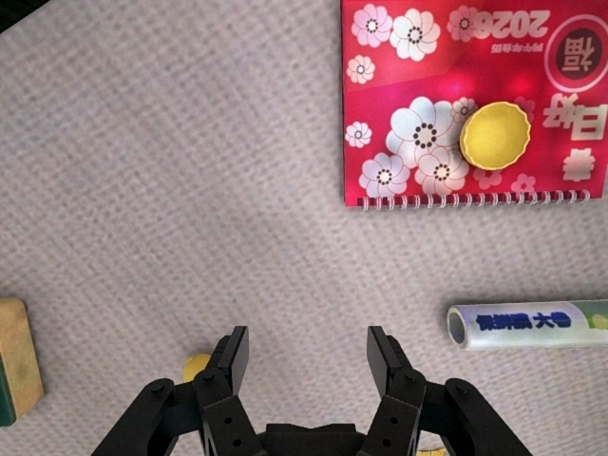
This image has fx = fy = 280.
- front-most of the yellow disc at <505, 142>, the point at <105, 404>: The yellow disc at <505, 142>
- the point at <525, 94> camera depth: 216 mm
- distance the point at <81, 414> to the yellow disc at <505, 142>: 476 mm
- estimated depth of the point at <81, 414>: 298 mm
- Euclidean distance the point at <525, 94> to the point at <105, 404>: 476 mm
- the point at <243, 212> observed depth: 250 mm
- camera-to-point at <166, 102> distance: 231 mm
